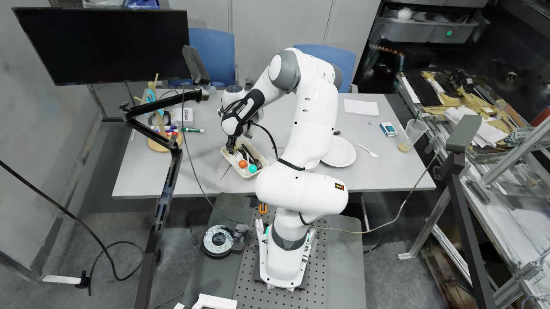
(1) Which is farther out, the beige tray @ (252, 149) or the white rectangular sheet @ (349, 108)?
Solution: The white rectangular sheet.
(2) Which of these is closer to the viewer: the plastic cup @ (407, 141) or pixel (321, 55)?
Solution: The plastic cup @ (407, 141).
(3) Looking at this photo, what's the depth of pixel (90, 40)?
Solution: Approximately 1.28 meters.
(4) Need to know the nearer one: pixel (304, 234) or pixel (55, 88).
Solution: Pixel (304, 234).
